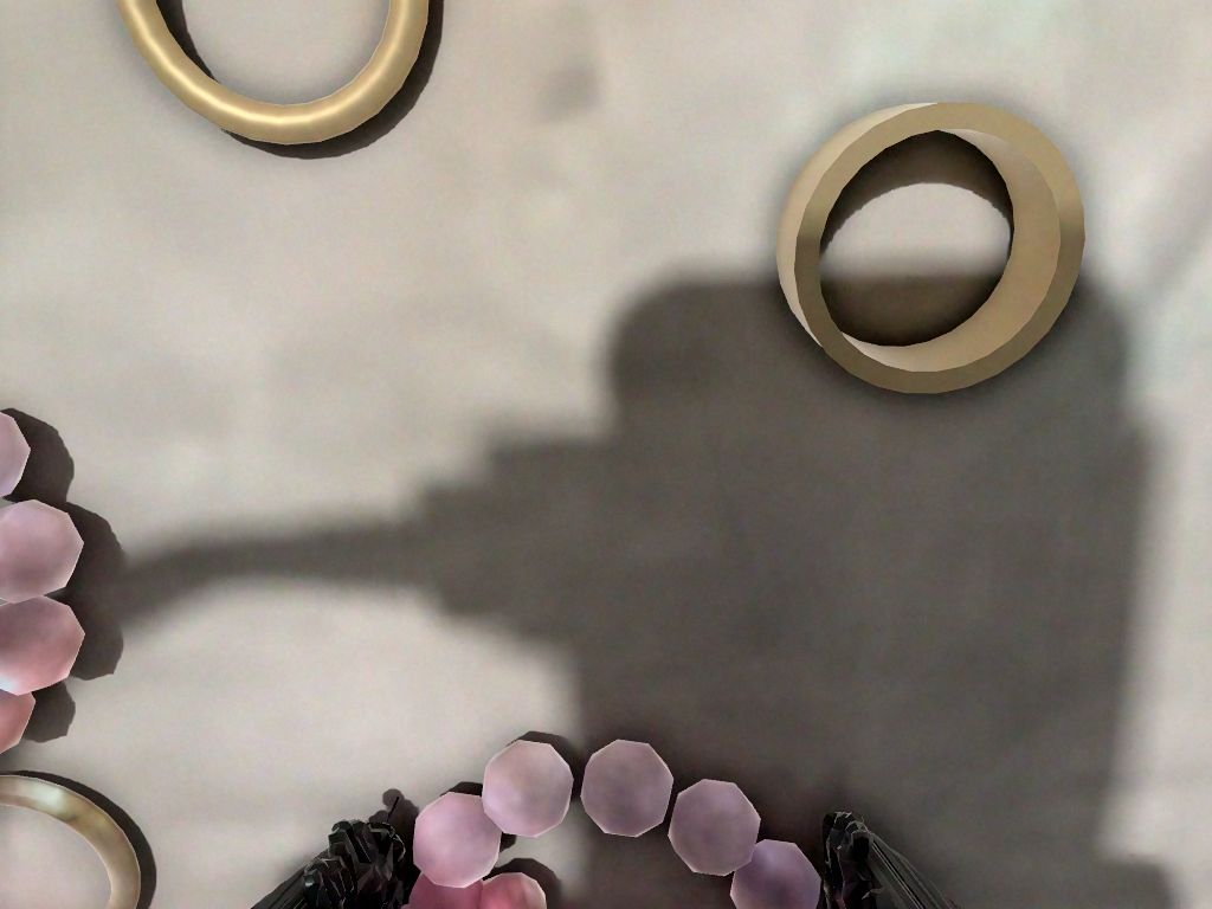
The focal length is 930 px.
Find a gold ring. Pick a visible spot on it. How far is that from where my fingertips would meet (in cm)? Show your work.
Where the fingertips would meet: pixel (609, 873), depth ~ 9.4 cm
Gold ring: pixel (114, 837), depth ~ 9.2 cm
Ahead = object depth - fingertip depth = 9.2 - 9.4 = -0.2 cm
Right of the fingertips ~ -4.9 cm
Down from the fingertips ~ -0.4 cm
Straight-line distance = sqrt(ahead**2 + right**2 + down**2) = sqrt((-0.2)**2 + (-4.9)**2 + (-0.4)**2) = 4.9 cm
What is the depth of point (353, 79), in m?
0.068
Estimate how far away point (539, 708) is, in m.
0.090
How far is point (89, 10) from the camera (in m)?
0.069
